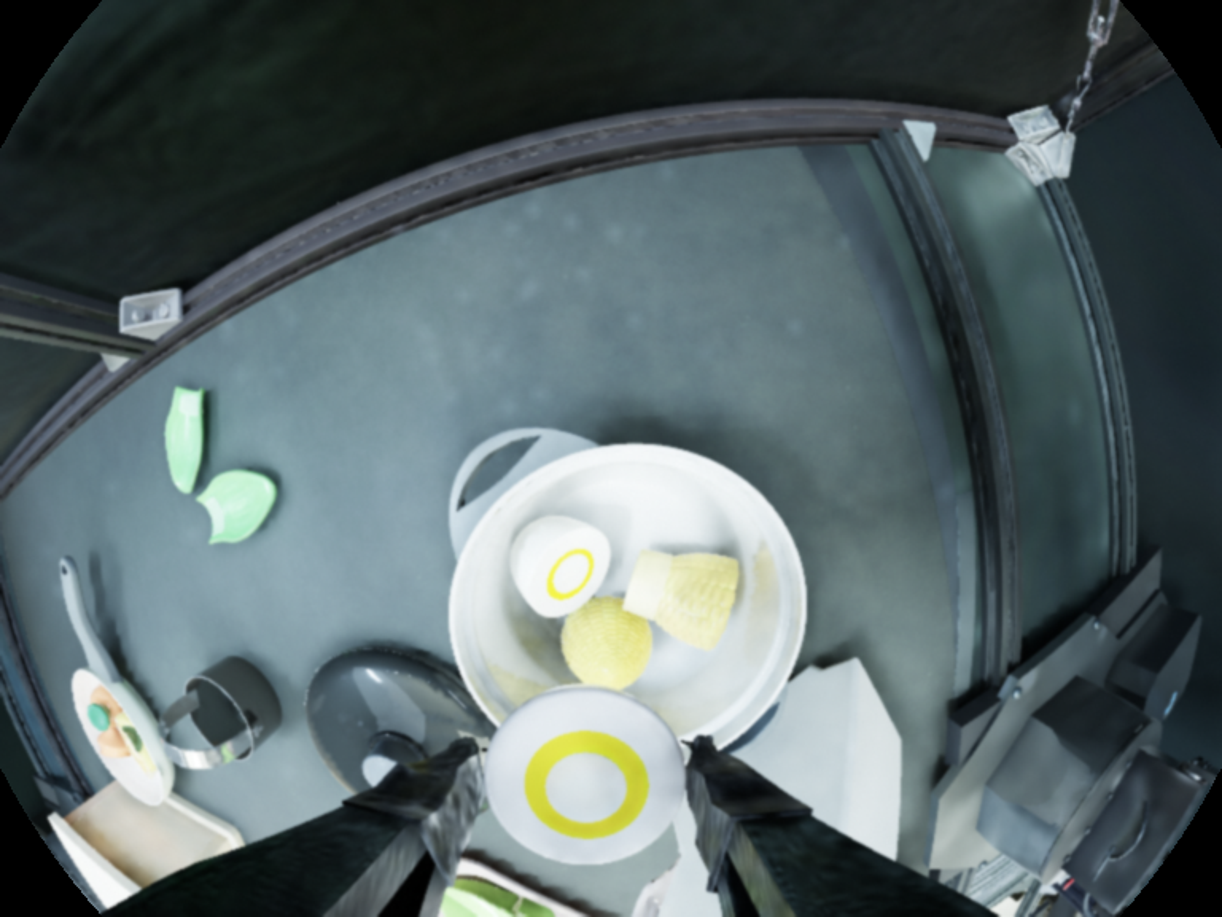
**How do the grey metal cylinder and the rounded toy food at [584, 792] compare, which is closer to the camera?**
The rounded toy food

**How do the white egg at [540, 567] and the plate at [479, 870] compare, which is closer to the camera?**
The white egg

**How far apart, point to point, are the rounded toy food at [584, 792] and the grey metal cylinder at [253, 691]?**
About 222 mm

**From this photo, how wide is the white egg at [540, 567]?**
About 36 mm

